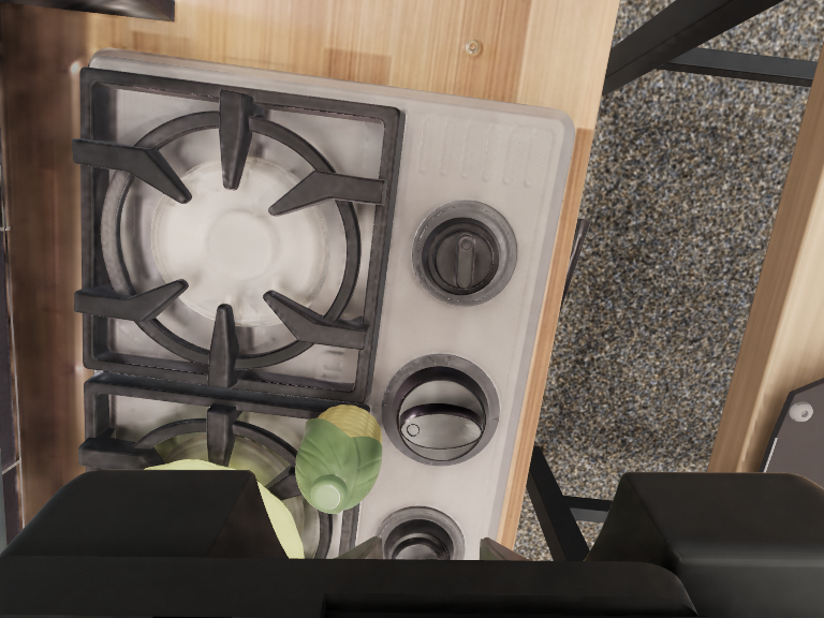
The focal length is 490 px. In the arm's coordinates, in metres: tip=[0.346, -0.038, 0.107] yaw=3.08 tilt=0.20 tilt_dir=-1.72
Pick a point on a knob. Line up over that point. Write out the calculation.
Knob: pixel (441, 405)
Going straight down, the gripper lands at: (426, 433)
Offset right in the picture ≈ 0.007 m
Offset up in the picture ≈ 0.010 m
Picture right, in the arm's axes = (cos(yaw), sin(yaw)) = (cos(3.08), sin(3.08)) = (-0.998, 0.062)
Picture up, in the arm's axes = (-sin(yaw), cos(yaw)) = (-0.062, -0.998)
Move = offset right × picture right + offset up × picture up = 0.007 × (-0.998, 0.062) + 0.010 × (-0.062, -0.998) = (-0.008, -0.010) m
Target = tip + move = (0.346, -0.038) + (-0.008, -0.010) = (0.338, -0.048) m
Length of the move = √((-0.008)² + (-0.010)²) = 0.013 m
Lined up before the move (within 0.02 m)? 0.013 < 0.02, so yes
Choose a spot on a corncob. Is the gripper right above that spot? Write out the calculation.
Corncob: pixel (347, 438)
Going straight down, the gripper lands at: (426, 433)
Offset right in the picture ≈ -0.033 m
Offset up in the picture ≈ 0.009 m
Picture right, in the arm's axes = (cos(yaw), sin(yaw)) = (cos(3.08), sin(3.08)) = (-0.998, 0.062)
Picture up, in the arm's axes = (-sin(yaw), cos(yaw)) = (-0.062, -0.998)
Move = offset right × picture right + offset up × picture up = -0.033 × (-0.998, 0.062) + 0.009 × (-0.062, -0.998) = (0.032, -0.011) m
Target = tip + move = (0.346, -0.038) + (0.032, -0.011) = (0.378, -0.049) m
Length of the move = √(0.032² + (-0.011)²) = 0.034 m
Lined up (within 0.02 m)? 0.034 ≥ 0.02, so no
